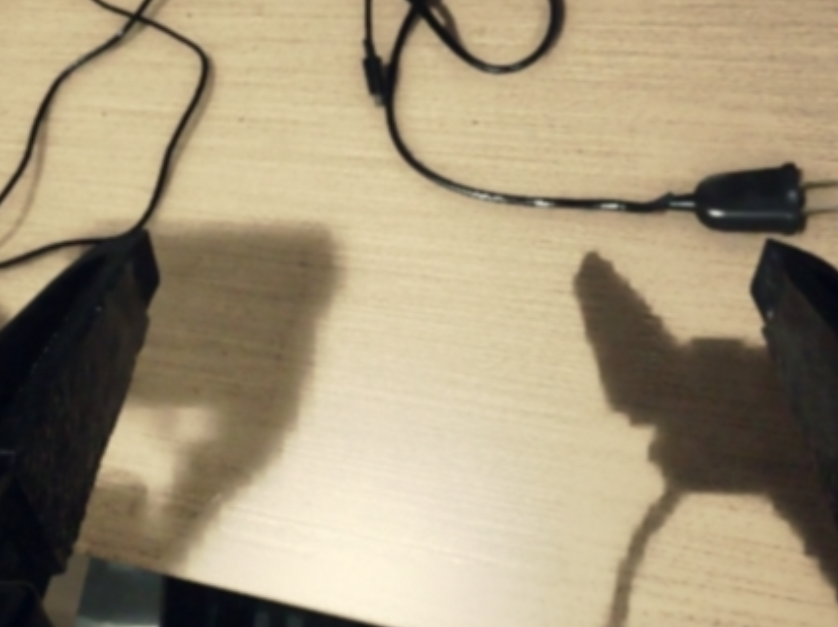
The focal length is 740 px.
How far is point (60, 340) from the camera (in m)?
0.095
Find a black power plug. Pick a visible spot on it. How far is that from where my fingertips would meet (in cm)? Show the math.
Where the fingertips would meet: pixel (459, 257), depth ≈ 12.4 cm
Black power plug: pixel (748, 209), depth ≈ 28.1 cm
Ahead = object depth - fingertip depth = 28.1 - 12.4 = 15.7 cm
Right of the fingertips ≈ 11.6 cm
Down from the fingertips ≈ -1.7 cm
Straight-line distance = √(ahead² + right² + down²) = √(15.7² + 11.6² + (-1.7)²) = 19.6 cm
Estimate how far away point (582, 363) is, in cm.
29.3
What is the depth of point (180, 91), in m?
0.372
